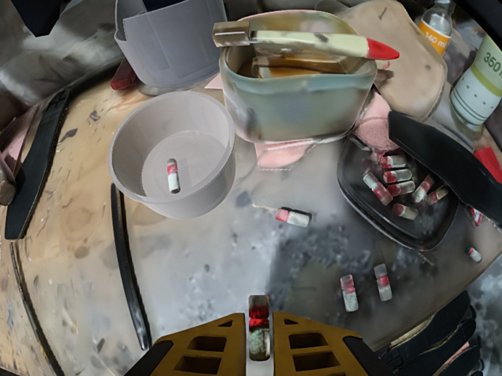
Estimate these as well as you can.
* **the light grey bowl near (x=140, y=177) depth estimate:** 176 mm
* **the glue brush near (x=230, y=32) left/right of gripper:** left
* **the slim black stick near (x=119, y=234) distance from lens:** 156 mm
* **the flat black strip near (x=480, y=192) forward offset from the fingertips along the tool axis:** 63 mm
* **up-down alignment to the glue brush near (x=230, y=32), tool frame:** up 139 mm
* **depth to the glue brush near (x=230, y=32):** 128 mm
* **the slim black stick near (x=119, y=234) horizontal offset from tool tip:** left 107 mm
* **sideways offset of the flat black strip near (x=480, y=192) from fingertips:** right 196 mm
